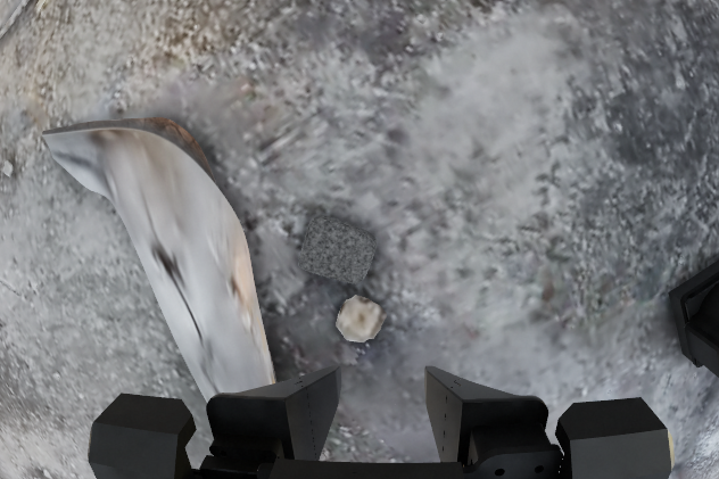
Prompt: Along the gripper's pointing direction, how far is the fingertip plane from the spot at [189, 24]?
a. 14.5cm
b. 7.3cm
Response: b.

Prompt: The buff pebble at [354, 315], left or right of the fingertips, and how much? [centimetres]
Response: Left by 2.0cm.

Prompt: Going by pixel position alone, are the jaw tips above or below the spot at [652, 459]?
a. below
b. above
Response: b.

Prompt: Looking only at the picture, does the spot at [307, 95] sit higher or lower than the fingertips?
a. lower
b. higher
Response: b.

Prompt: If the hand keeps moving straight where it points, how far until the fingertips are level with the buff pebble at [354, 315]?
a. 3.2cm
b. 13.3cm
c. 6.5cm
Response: c.

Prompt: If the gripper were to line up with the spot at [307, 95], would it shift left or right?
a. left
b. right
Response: a.

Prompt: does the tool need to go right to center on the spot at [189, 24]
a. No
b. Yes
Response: a.

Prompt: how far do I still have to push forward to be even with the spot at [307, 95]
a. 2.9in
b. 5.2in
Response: a.

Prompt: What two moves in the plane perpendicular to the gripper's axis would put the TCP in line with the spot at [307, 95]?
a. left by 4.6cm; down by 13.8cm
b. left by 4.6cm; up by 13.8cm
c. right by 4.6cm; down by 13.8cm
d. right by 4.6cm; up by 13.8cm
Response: b.

